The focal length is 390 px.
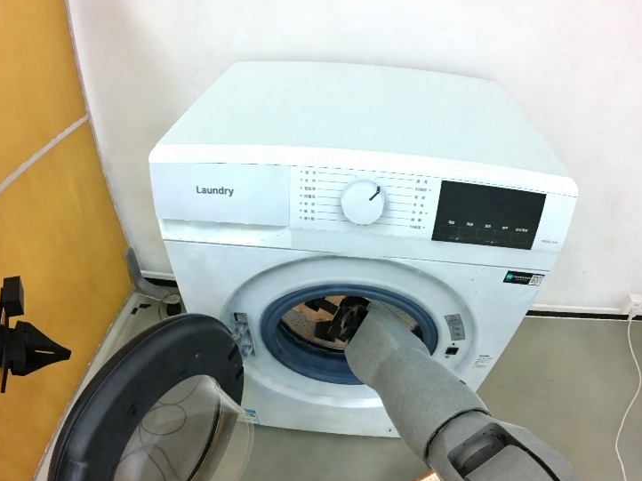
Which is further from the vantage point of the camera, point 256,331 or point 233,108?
point 256,331

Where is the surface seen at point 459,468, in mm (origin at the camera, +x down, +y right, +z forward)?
(229, 141, 331)

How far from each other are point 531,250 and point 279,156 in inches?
14.74

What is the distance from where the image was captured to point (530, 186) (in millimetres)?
463

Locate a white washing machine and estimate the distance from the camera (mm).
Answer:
[442, 235], 507 mm

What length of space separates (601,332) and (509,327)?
3.485 ft

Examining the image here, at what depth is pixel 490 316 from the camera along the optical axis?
59.7 cm

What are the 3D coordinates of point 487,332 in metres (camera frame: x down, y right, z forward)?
(0.157, 0.291, 0.625)

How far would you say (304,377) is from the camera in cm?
81.9

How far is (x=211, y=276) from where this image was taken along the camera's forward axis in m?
0.601

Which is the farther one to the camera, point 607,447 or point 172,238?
point 607,447

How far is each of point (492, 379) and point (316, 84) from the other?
1.045 m

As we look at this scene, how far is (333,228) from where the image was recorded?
52.0 centimetres

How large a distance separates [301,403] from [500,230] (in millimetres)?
617

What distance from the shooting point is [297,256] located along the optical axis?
21.85 inches

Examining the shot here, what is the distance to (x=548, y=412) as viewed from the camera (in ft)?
3.397

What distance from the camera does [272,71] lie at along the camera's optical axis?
2.482 feet
